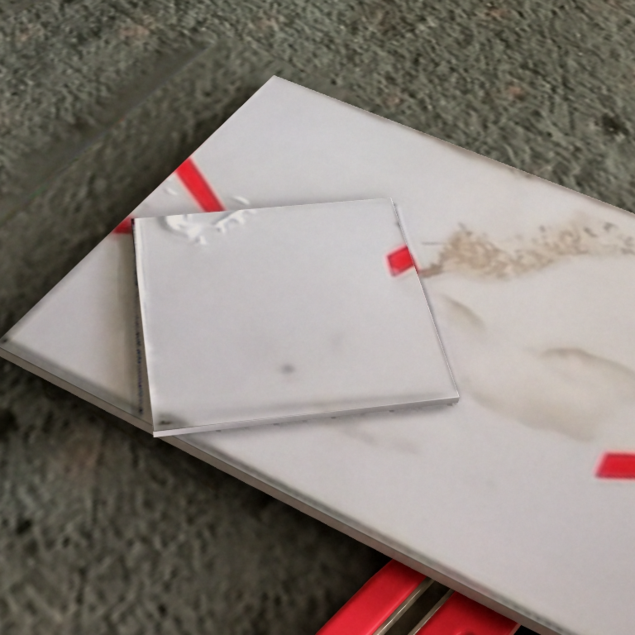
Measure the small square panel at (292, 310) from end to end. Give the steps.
Physical size ≈ 9.2 cm
Endpoints: (142, 328), (424, 296)
Size in pixels = √((424 - 142)² + (328 - 296)²) = 284 px
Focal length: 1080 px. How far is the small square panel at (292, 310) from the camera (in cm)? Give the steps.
Distance = focal length · physical size / size in pixels = 1080 · 9.2 / 284 = 35.0 cm
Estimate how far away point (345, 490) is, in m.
0.31
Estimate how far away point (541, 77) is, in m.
0.45
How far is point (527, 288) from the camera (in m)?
0.36
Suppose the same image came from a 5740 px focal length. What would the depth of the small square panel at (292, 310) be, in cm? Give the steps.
Distance = focal length · physical size / size in pixels = 5740 · 9.2 / 284 = 185.9 cm
